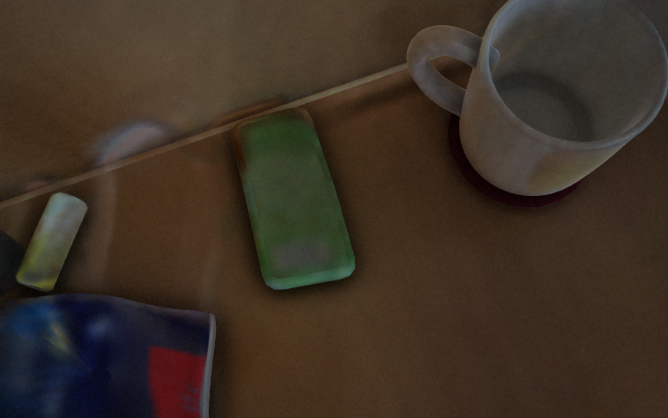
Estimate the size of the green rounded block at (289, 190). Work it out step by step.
Physical size ≈ 9.8 cm
Opposite edges: (270, 113), (312, 283)
Size in the image = sqrt((312 - 270)^2 + (283 - 113)^2) = 175 px
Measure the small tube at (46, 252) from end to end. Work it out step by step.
Physical size ≈ 5.0 cm
Opposite edges: (31, 288), (71, 196)
Size in the image = sqrt((71 - 31)^2 + (288 - 196)^2) = 100 px
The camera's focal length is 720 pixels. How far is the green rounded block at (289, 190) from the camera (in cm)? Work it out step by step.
Distance from the camera = focal length * physical size / size in the image = 720 * 9.8 / 175 = 40.3 cm
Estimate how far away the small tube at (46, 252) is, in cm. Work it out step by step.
Distance from the camera = focal length * physical size / size in the image = 720 * 5.0 / 100 = 36.0 cm
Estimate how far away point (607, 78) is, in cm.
38.3
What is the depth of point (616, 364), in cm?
37.5
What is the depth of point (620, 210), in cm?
40.3
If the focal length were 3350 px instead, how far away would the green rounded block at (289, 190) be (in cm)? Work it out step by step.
Distance from the camera = focal length * physical size / size in the image = 3350 * 9.8 / 175 = 187.6 cm
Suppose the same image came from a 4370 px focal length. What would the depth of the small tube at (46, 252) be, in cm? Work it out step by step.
Distance from the camera = focal length * physical size / size in the image = 4370 * 5.0 / 100 = 218.5 cm
